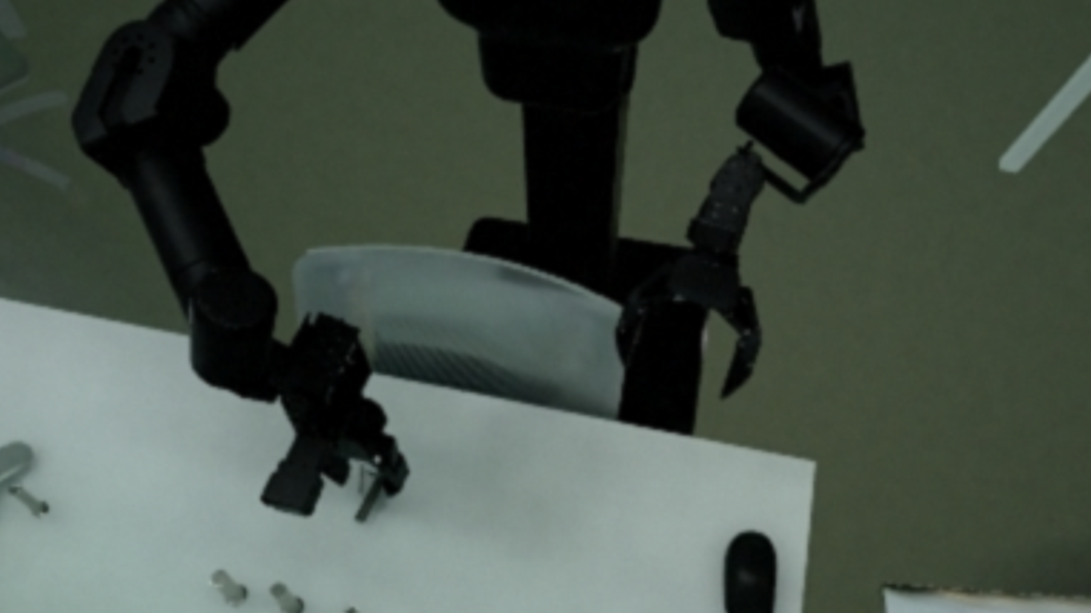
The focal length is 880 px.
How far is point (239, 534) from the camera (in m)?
1.100
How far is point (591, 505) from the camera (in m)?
1.135
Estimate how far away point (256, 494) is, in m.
1.129
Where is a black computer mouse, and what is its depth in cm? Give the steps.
Location: (745, 548)
Edge pixels: (721, 575), (776, 575)
Size in pixels = 776 − 721 = 55 px
Physical size ≈ 6.5 cm
Depth = focal length × physical size ÷ size in pixels = 880 × 6.5 ÷ 55 = 104.0 cm
